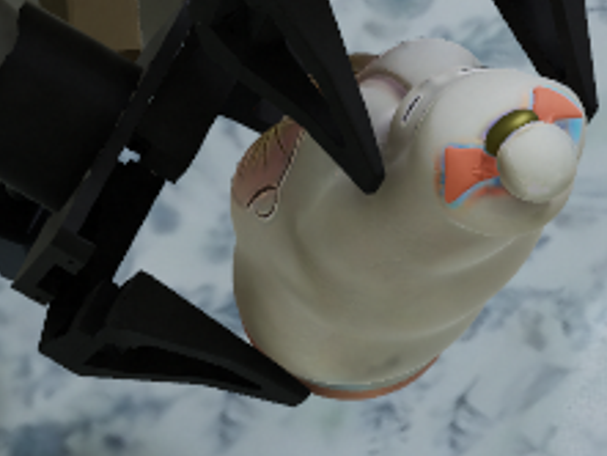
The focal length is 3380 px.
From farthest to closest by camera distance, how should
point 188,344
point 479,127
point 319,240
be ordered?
point 188,344 > point 319,240 > point 479,127

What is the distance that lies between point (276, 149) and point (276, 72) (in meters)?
0.047

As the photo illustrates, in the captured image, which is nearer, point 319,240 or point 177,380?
point 319,240

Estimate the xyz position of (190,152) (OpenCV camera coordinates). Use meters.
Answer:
(-0.037, -0.025, 1.111)

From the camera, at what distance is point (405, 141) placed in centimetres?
99.1

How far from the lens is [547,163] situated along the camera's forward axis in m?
0.952

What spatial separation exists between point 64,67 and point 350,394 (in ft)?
0.481

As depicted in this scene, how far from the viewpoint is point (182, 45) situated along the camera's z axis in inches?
44.14

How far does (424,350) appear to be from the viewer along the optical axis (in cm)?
110.2

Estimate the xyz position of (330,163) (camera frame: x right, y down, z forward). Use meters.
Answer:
(0.008, -0.020, 1.028)

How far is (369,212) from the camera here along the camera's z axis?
100.4cm

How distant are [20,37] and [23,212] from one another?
0.334 ft

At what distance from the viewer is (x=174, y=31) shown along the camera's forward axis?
1.123 meters

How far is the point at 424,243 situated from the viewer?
994 millimetres

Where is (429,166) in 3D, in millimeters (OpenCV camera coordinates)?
(36, -18, 973)

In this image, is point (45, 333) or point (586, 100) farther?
point (45, 333)

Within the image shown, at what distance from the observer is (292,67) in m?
1.021

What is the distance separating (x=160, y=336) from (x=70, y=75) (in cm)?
9.1

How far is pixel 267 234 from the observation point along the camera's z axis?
1067 mm

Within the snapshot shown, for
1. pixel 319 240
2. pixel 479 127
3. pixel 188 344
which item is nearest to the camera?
pixel 479 127

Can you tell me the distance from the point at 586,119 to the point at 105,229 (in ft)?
0.664

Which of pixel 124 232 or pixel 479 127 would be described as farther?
pixel 124 232

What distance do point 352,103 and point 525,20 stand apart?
0.082 meters
